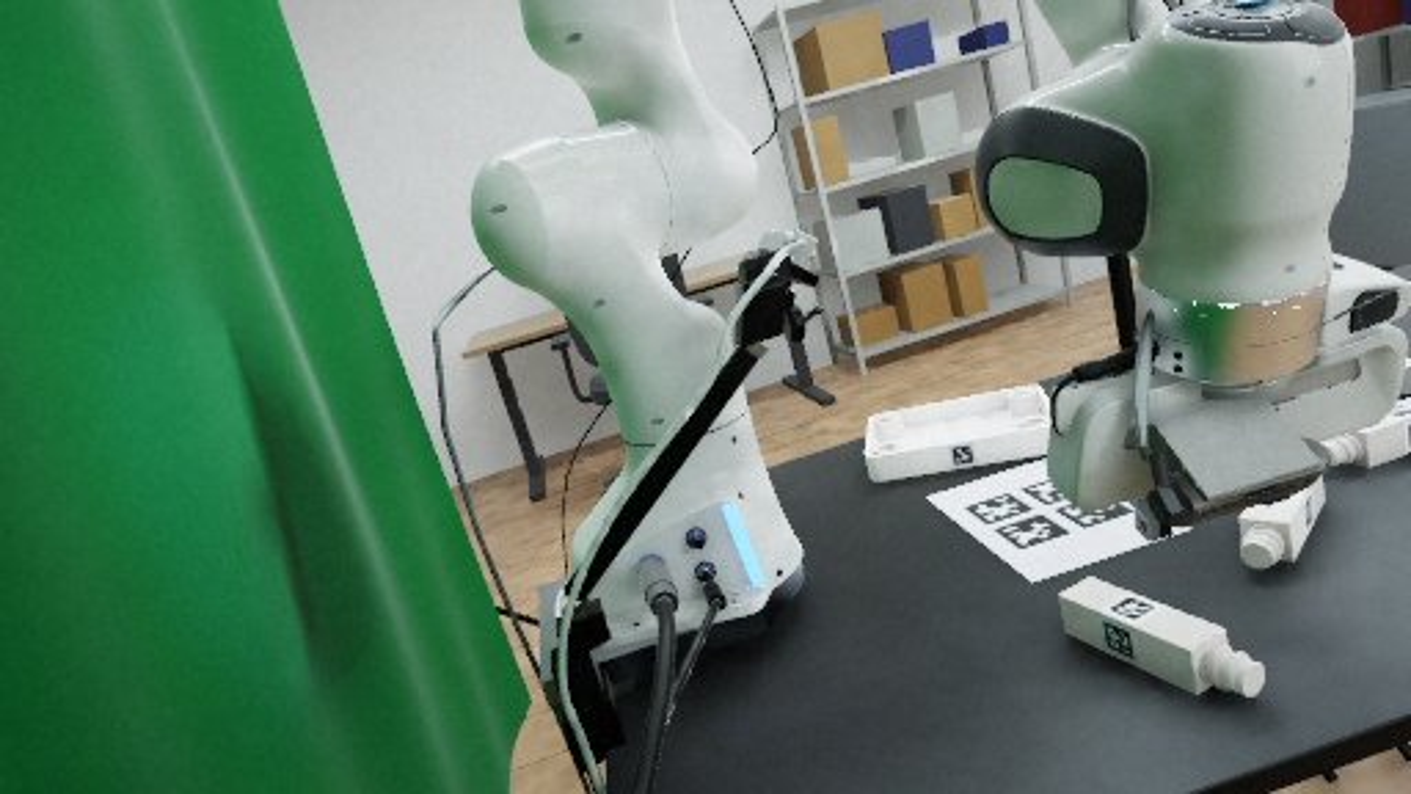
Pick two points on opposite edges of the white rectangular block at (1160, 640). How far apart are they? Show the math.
Real span ~ 4.3 cm
Edge pixels: (1147, 672), (1173, 609)
Apparent span = sqrt((1173 - 1147)**2 + (672 - 609)**2) = 68 px
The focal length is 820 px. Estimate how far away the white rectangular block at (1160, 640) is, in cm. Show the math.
Distance from the camera = focal length * real span / apparent span = 820 * 4.3 / 68 = 51.9 cm
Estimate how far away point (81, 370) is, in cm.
77.6
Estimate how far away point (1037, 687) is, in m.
0.536
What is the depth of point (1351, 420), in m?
0.480
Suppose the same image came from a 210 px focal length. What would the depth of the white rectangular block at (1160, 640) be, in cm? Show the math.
Distance from the camera = focal length * real span / apparent span = 210 * 4.3 / 68 = 13.3 cm
